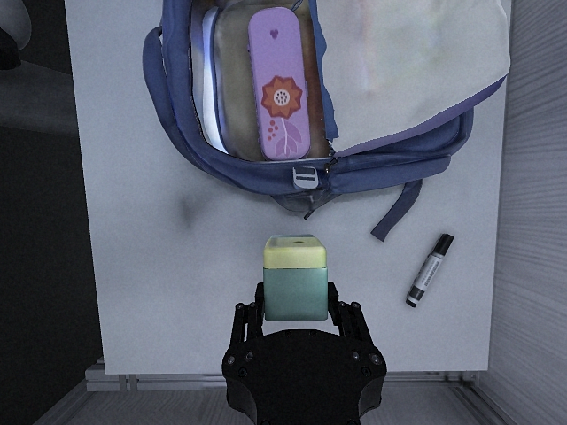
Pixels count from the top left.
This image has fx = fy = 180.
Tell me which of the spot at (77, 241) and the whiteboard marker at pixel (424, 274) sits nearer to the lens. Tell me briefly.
The whiteboard marker at pixel (424, 274) is in front.
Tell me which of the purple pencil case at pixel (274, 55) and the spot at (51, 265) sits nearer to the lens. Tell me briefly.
The purple pencil case at pixel (274, 55) is in front.
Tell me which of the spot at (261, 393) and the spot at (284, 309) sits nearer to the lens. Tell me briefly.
The spot at (261, 393) is in front.
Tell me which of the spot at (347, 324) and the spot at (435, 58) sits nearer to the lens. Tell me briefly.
The spot at (347, 324) is in front.
